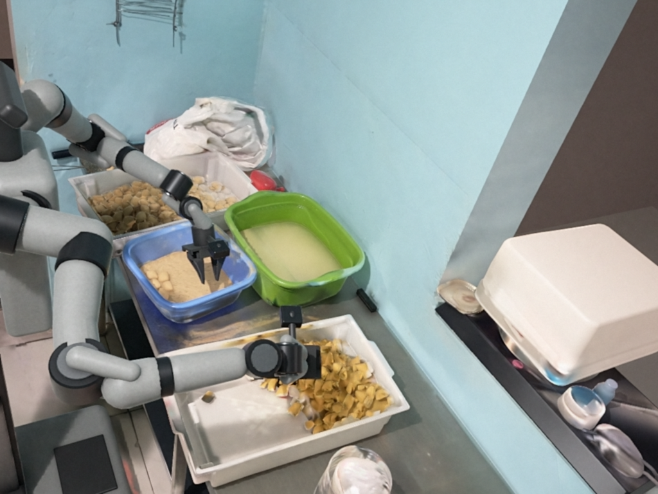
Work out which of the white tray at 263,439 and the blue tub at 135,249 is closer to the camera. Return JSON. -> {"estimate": "white tray"}
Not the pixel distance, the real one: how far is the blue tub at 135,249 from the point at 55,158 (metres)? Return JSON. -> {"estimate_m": 0.61}
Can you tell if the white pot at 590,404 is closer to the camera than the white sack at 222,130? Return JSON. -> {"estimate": true}
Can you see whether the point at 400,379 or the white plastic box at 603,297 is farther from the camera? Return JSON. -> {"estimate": "point at 400,379"}
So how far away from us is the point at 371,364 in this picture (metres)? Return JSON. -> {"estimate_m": 1.43}
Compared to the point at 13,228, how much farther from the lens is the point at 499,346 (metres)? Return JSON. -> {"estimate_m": 0.34}
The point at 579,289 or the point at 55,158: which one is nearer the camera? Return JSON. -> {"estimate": "point at 579,289"}
